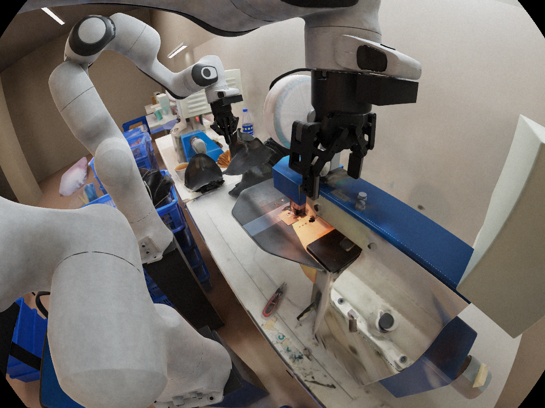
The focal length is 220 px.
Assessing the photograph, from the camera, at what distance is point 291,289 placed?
526 mm

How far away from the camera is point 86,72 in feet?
1.078

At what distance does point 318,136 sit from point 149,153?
2176 millimetres

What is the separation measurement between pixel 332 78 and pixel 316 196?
146 mm

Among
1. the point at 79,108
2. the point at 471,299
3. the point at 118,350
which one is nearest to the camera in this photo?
the point at 118,350

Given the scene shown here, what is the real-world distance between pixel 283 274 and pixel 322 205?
0.281 meters

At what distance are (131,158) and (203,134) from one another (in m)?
0.638

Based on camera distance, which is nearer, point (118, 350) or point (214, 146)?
point (118, 350)

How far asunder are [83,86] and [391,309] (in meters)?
0.732

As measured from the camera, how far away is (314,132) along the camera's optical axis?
0.723 feet

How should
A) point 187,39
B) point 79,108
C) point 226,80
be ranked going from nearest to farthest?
point 79,108
point 226,80
point 187,39

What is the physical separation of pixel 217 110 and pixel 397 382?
0.906 metres

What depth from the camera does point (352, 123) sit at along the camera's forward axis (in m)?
0.250

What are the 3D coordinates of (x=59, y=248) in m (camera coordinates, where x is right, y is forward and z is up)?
(-0.199, 0.134, -0.042)

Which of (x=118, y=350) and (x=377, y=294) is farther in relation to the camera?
(x=377, y=294)

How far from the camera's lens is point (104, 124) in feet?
1.387

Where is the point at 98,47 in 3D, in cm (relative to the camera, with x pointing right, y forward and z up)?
(-38.3, 28.6, 34.7)

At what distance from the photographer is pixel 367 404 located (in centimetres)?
27.6

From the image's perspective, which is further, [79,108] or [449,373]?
[79,108]

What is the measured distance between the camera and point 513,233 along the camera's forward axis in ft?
0.358

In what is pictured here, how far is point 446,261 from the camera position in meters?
0.212

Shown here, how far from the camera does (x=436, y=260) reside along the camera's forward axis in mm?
216

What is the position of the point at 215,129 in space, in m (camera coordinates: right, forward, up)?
(-0.209, 0.753, 0.273)
